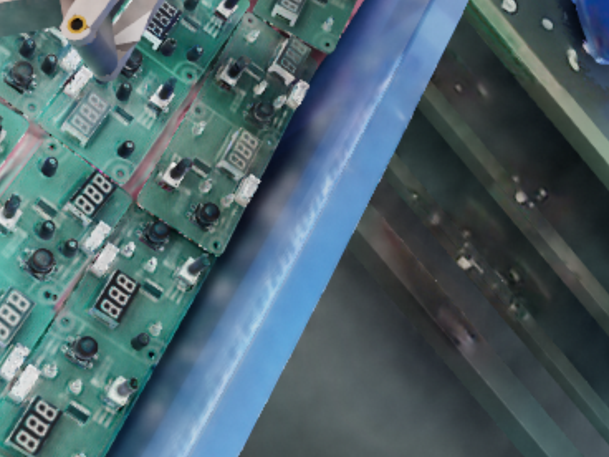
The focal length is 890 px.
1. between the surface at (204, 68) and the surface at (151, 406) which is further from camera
the surface at (204, 68)
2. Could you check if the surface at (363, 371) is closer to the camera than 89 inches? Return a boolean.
true
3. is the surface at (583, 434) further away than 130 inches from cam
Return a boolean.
false
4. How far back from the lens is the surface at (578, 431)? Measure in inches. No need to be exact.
56 inches
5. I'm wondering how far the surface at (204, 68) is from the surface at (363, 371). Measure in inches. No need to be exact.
34 inches
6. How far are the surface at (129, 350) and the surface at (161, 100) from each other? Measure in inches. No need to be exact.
5 inches
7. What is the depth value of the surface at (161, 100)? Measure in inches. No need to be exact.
17 inches
